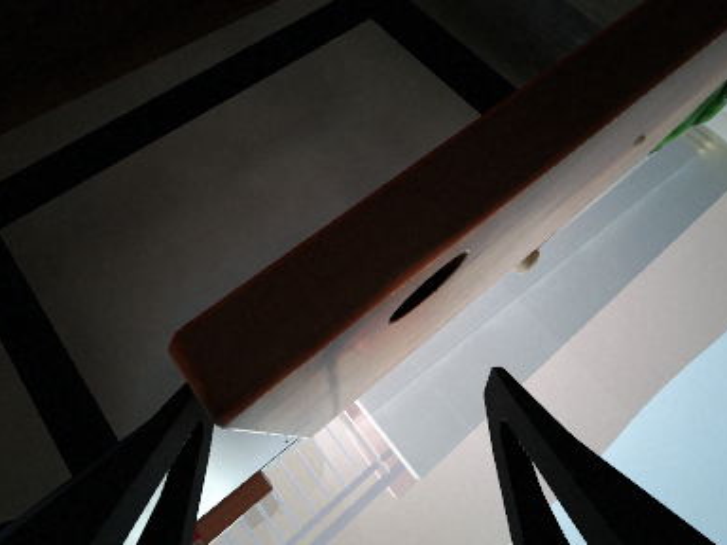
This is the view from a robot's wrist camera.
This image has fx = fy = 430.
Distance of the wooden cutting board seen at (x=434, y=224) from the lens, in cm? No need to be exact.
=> around 10 centimetres
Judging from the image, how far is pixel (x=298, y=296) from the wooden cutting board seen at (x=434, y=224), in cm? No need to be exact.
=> around 4 centimetres
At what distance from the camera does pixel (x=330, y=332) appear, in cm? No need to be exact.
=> around 9 centimetres
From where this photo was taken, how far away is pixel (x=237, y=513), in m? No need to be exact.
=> around 0.52 metres
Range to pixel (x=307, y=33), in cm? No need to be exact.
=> around 56 centimetres
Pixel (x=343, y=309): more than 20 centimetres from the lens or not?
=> no
